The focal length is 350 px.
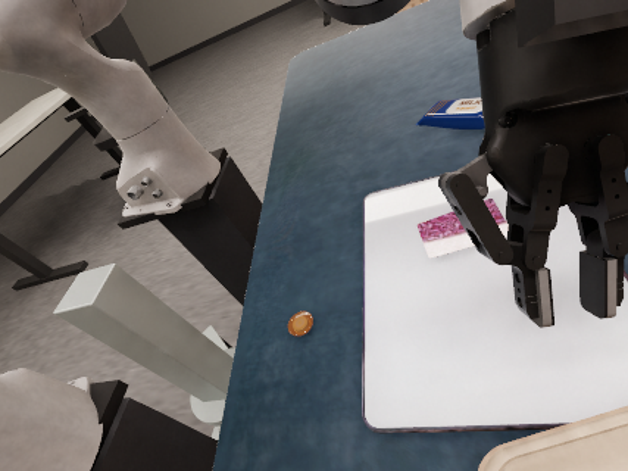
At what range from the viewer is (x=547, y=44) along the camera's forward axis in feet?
0.51

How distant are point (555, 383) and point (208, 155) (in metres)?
0.65

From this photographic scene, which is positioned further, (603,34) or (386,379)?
(386,379)

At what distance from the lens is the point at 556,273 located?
30.9 cm

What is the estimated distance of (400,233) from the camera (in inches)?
16.35

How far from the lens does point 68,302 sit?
1.827 feet

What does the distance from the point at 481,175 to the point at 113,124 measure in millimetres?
595

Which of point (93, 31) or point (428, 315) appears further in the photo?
point (93, 31)

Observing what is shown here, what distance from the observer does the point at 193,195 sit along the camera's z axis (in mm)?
673

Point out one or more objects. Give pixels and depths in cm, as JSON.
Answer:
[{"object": "blue cookie pack", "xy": [444, 112], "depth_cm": 51.9}]

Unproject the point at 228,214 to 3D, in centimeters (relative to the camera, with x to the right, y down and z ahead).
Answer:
(-16.8, -4.2, 70.8)

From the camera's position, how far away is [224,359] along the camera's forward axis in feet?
2.57

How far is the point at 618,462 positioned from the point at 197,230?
2.283 ft

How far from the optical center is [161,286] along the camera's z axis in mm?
1797

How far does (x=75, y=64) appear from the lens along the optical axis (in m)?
0.51

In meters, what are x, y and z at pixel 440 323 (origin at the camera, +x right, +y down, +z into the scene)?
(0.117, 0.081, 0.322)

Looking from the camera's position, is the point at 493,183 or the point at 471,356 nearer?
the point at 471,356

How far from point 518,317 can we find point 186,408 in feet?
4.12
